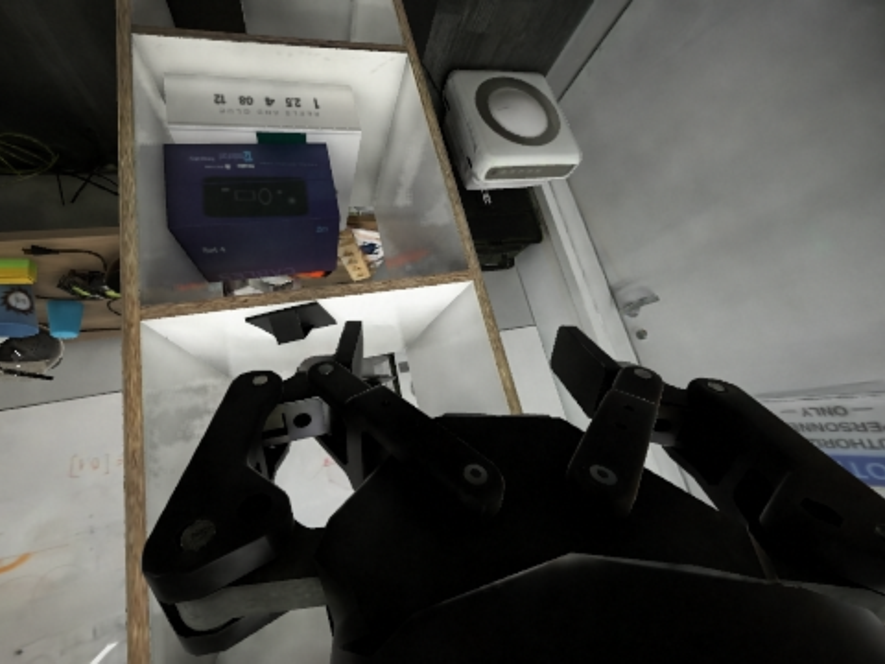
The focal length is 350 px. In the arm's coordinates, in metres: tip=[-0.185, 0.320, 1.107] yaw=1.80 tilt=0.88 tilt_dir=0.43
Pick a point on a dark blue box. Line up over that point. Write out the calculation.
Dark blue box: at (246, 213)
Spot straight below the gripper: above the picture
Gap right in the picture: about -0.147 m
Gap up in the picture: about -0.180 m
Picture right, in the arm's axes = (cos(yaw), sin(yaw)) = (cos(1.80), sin(1.80)) = (-0.227, 0.974)
Picture up, in the arm's axes = (-sin(yaw), cos(yaw)) = (-0.974, -0.227)
Move = gap right * picture right + gap up * picture up = -0.147 * (-0.227, 0.974) + (-0.180) * (-0.974, -0.227) = (0.209, -0.102) m
Target = tip + move = (-0.185, 0.320) + (0.209, -0.102) = (0.024, 0.218) m
Length of the move = sqrt(0.209^2 + (-0.102)^2) = 0.233 m
Lined up to begin with (within 0.02 m)? 0.233 >= 0.02, so no
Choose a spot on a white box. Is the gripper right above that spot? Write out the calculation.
White box: at (271, 111)
Spot straight below the gripper: above the picture
Gap right in the picture: about -0.101 m
Gap up in the picture: about -0.168 m
Picture right, in the arm's axes = (cos(yaw), sin(yaw)) = (cos(1.80), sin(1.80)) = (-0.227, 0.974)
Picture up, in the arm's axes = (-sin(yaw), cos(yaw)) = (-0.974, -0.227)
Move = gap right * picture right + gap up * picture up = -0.101 * (-0.227, 0.974) + (-0.168) * (-0.974, -0.227) = (0.187, -0.060) m
Target = tip + move = (-0.185, 0.320) + (0.187, -0.060) = (0.002, 0.260) m
Length of the move = sqrt(0.187^2 + (-0.060)^2) = 0.196 m
Lined up (within 0.02 m)? 0.196 >= 0.02, so no
